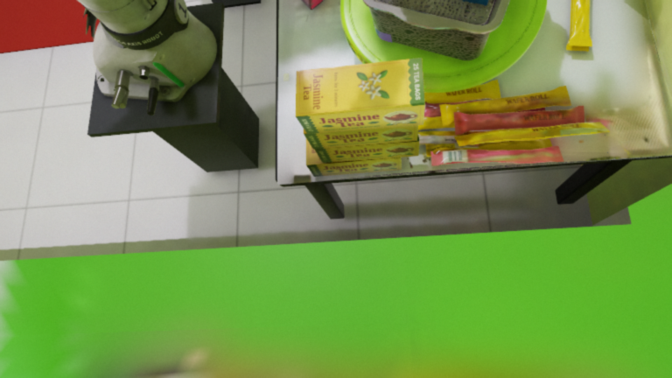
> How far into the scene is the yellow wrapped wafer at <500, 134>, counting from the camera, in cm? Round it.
65 centimetres
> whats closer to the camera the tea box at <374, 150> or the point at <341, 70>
The point at <341, 70>
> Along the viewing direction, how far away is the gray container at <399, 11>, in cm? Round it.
59 centimetres
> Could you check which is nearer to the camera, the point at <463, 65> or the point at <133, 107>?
The point at <463, 65>
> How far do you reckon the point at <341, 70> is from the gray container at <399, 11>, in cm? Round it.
15 centimetres
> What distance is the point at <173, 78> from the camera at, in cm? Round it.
76 centimetres
